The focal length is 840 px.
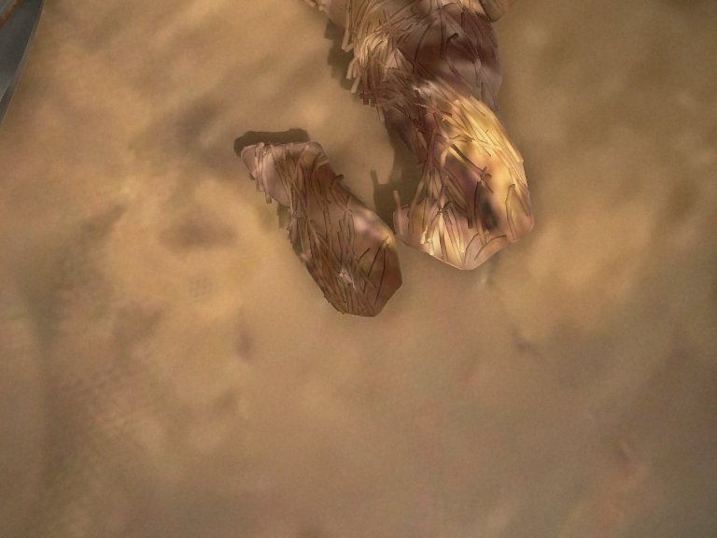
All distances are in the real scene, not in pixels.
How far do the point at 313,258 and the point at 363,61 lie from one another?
4.2cm

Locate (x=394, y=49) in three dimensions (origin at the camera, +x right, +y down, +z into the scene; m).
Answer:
(0.007, -0.045, 0.172)

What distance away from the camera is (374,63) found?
0.173 meters

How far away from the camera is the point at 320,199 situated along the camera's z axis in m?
0.171

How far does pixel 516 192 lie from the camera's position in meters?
0.178

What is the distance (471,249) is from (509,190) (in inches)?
0.58

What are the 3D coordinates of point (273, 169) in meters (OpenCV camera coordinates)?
(-0.018, -0.021, 0.175)

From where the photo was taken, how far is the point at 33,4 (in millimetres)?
174

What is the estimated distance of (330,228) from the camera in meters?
0.171

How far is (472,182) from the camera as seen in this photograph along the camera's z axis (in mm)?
174

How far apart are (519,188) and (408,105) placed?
0.030m

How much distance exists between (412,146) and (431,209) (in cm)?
1.4

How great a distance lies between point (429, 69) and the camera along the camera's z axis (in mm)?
170

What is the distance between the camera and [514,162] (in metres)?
0.178
